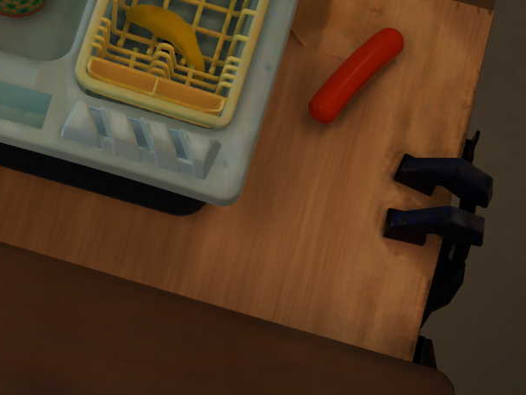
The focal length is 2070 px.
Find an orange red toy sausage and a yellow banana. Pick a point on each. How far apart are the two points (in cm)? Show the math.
Orange red toy sausage: pixel (380, 44), depth ≈ 172.3 cm
Yellow banana: pixel (179, 33), depth ≈ 167.9 cm
Gap in the image plane ≈ 16.9 cm
Depth gap = 172.3 - 167.9 = 4.4 cm
Total distance = √(gap in the image plane² + depth gap²) = √(16.9² + 4.4²) = 17.5 cm
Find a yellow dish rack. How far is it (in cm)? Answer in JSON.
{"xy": [107, 73], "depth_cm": 165.1}
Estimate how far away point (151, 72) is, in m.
1.645
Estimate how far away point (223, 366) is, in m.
1.525
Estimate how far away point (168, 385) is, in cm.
151.6
